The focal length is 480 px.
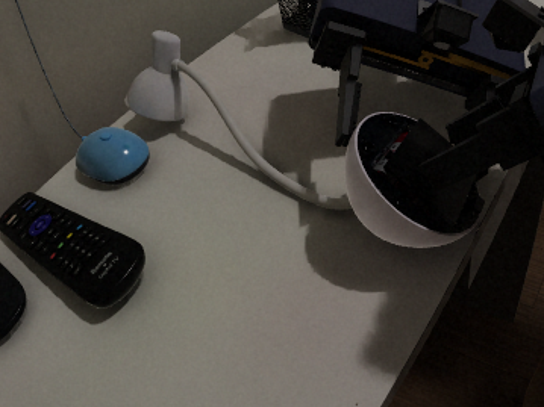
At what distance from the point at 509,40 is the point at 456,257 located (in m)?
0.133

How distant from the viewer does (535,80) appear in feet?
0.491

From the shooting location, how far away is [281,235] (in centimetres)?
31.4

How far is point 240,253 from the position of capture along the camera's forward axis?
1.022 feet

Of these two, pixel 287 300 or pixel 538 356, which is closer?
pixel 287 300

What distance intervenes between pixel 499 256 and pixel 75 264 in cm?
79.1

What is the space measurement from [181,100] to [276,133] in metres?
0.099

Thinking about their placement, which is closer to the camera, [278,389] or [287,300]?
[278,389]

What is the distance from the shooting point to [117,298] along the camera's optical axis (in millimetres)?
293

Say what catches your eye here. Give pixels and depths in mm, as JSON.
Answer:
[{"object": "light blue mouse", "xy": [117, 153], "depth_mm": 386}, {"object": "black remote control", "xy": [44, 224], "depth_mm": 358}, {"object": "dark mesh pen holder", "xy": [291, 26], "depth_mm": 526}]

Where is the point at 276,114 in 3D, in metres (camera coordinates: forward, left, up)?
(0.416, -0.003, 0.078)

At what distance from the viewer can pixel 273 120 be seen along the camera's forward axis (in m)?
0.410

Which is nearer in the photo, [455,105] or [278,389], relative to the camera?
[278,389]

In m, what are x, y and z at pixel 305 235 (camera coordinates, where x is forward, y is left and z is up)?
(0.308, -0.021, -0.020)

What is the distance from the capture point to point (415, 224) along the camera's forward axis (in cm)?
22.9

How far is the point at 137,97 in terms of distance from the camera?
1.361 ft

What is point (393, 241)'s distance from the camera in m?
0.253
